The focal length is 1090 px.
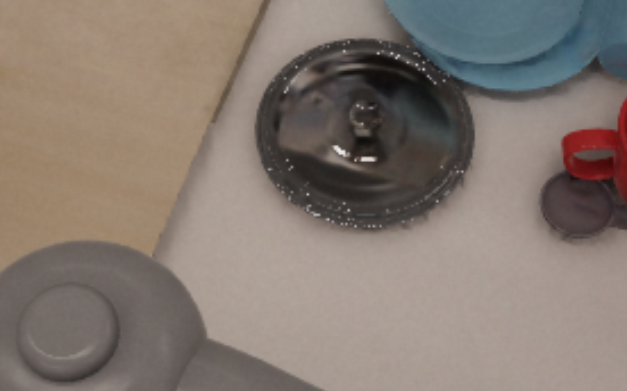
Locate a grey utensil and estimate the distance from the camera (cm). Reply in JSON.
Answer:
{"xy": [573, 214], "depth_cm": 46.9}

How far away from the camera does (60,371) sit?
4.98 inches

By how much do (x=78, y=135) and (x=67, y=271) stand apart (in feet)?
1.139

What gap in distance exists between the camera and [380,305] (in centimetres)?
45.1

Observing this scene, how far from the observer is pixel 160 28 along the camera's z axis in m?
0.499

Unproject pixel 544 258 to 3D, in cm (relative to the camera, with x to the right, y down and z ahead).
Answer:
(9.7, 2.6, 46.2)

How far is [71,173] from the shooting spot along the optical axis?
0.464 meters

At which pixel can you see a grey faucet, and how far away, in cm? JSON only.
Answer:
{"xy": [112, 353], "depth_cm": 13.0}

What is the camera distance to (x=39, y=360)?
127 millimetres

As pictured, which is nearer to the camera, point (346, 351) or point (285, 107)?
point (346, 351)

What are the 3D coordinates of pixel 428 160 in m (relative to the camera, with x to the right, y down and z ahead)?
(0.050, -0.015, 0.473)

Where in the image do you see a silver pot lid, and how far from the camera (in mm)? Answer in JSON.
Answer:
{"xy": [387, 164], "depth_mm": 472}

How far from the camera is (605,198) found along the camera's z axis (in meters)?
0.470

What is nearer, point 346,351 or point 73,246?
point 73,246

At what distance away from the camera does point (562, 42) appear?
1.668 feet

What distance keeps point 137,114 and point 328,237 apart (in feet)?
0.327

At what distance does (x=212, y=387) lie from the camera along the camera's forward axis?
0.434 ft

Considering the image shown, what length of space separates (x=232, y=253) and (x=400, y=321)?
3.00 inches

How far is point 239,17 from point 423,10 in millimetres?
85

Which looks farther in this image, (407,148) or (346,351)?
(407,148)
